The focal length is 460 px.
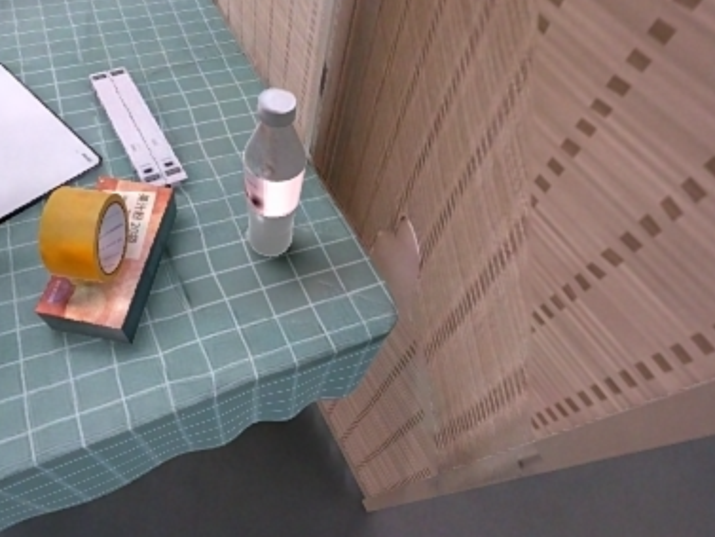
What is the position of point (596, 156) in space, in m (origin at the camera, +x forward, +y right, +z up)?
(0.327, 0.147, 0.071)

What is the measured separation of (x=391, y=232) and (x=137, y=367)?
0.338 m

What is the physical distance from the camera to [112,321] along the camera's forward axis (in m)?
0.440

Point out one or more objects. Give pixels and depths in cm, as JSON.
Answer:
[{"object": "long white box", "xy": [150, 154], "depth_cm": 61.0}, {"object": "yellow tape roll", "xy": [73, 230], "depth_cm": 39.1}, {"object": "clear plastic bottle", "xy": [272, 147], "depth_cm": 43.9}]

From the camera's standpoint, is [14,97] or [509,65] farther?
[14,97]

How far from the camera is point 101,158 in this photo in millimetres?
599

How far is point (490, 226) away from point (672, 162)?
150 millimetres

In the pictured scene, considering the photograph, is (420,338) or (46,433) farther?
(420,338)

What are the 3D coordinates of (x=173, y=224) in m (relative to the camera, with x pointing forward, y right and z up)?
(0.576, -0.249, 0.058)

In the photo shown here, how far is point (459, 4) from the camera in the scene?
0.386 meters

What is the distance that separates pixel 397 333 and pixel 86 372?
0.402 metres

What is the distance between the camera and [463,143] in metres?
0.425

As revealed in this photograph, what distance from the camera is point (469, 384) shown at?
0.544 meters

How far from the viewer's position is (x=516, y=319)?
442mm

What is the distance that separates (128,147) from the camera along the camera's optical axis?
0.608 meters

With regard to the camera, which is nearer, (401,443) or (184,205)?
(184,205)

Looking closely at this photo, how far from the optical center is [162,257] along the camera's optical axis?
547 mm

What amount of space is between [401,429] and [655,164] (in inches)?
22.58
